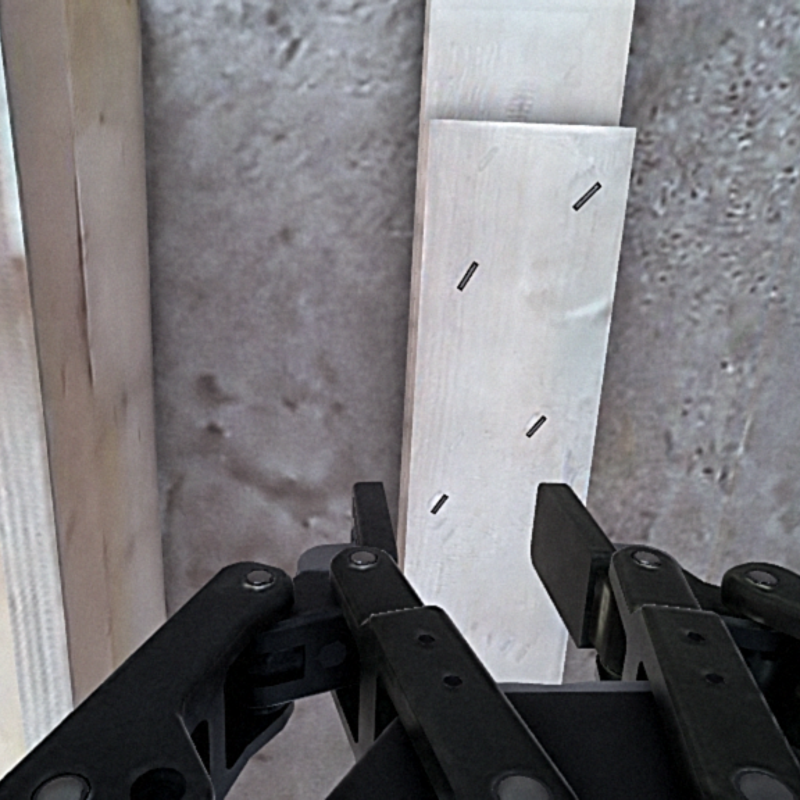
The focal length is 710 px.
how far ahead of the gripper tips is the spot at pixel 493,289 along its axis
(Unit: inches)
4.4 in
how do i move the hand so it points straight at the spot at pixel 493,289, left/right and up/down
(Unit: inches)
right 1.3 in / up 1.6 in
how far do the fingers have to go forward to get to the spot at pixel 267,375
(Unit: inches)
5.9 in
